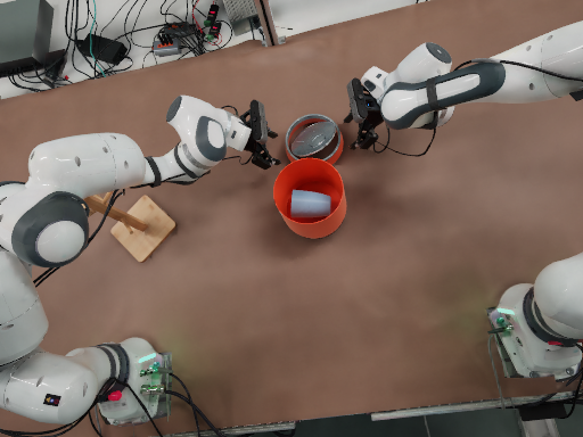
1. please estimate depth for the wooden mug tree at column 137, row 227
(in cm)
108.2 centimeters.
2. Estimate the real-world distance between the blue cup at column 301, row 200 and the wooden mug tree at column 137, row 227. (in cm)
50.5 centimeters.
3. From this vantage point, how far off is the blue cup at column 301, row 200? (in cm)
97.7 centimeters.
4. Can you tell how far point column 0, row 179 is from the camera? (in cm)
127.9 centimeters.
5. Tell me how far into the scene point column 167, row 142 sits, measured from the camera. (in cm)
121.3 centimeters.
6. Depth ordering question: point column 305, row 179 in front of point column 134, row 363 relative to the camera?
No.
